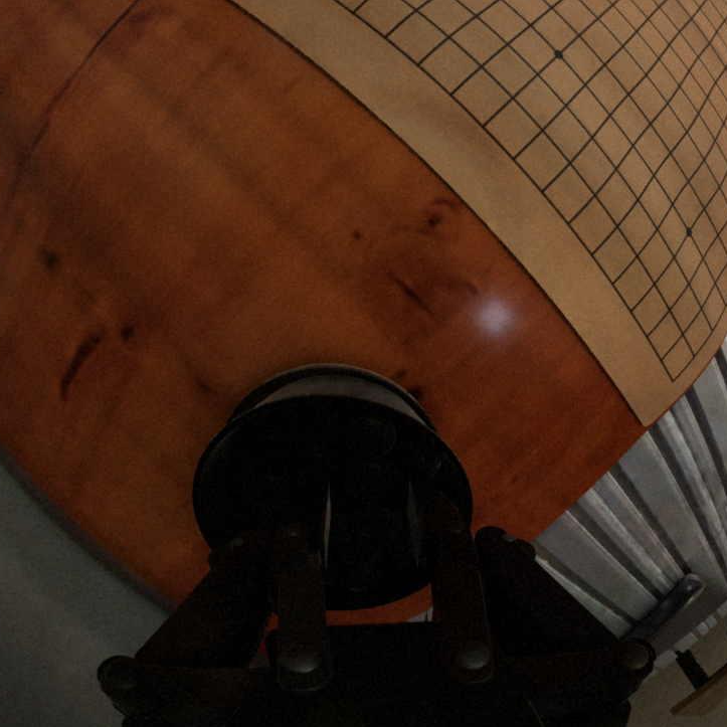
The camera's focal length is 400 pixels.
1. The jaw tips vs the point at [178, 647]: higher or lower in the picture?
higher
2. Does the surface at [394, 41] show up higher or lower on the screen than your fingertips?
higher
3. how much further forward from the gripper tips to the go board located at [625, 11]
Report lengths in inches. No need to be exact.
2
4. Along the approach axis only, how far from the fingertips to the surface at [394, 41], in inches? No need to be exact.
2
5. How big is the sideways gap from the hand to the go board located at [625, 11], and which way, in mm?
168 to the right
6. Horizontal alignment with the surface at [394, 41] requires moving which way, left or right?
right
